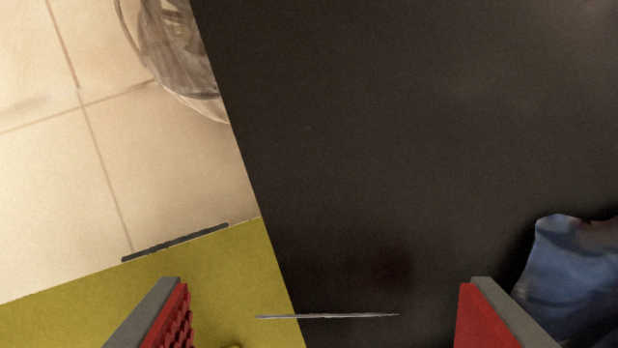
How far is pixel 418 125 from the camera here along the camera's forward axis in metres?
0.13

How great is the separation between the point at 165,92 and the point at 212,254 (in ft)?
1.42

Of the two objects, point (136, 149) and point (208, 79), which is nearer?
point (208, 79)

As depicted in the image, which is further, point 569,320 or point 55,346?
point 55,346

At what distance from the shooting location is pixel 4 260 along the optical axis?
2.826 ft

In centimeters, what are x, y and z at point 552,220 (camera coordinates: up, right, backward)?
(-1.4, 7.5, -12.6)

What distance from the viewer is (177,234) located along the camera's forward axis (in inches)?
34.32

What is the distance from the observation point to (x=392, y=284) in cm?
12.8

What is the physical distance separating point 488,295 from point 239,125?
0.08 meters

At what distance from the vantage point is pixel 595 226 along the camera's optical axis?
0.12 meters

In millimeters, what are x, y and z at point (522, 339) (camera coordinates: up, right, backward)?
(-31, 40, -77)

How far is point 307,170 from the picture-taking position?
0.418 feet

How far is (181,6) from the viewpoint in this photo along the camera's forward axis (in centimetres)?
57.5

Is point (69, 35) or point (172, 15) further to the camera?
point (69, 35)

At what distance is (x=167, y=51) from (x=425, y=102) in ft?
1.74

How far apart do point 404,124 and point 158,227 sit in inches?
32.71

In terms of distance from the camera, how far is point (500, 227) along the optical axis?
5.09 inches
